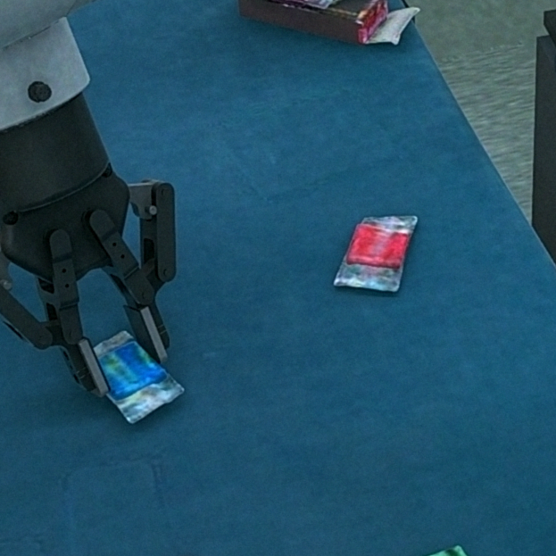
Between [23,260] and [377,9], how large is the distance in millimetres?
437

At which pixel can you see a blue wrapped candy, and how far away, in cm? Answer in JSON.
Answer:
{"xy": [130, 382], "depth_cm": 89.7}

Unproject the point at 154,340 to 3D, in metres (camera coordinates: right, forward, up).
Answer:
(-0.073, 0.904, -0.037)

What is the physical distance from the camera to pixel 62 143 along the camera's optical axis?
0.827m

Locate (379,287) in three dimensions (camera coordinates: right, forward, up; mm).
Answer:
(64, 957, -6)

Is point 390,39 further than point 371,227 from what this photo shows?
Yes

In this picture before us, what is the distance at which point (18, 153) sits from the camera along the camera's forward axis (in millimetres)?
821

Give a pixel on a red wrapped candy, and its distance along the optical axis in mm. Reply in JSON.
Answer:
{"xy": [374, 235], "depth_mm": 987}

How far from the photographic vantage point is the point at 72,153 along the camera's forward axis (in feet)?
2.730

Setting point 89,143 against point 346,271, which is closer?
point 89,143

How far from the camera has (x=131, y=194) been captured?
88.9cm

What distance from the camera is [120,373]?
0.904 meters

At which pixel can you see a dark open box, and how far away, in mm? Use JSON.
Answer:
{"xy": [360, 10], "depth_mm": 1172}

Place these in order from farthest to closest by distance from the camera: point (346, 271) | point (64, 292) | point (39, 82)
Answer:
point (346, 271), point (64, 292), point (39, 82)

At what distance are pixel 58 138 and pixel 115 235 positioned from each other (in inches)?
2.94

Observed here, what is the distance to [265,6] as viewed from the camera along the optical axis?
1.200m

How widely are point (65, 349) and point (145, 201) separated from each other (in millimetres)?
99

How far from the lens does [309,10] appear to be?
1.179 m

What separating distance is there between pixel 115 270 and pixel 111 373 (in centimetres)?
6.4

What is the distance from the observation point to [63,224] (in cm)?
86.3
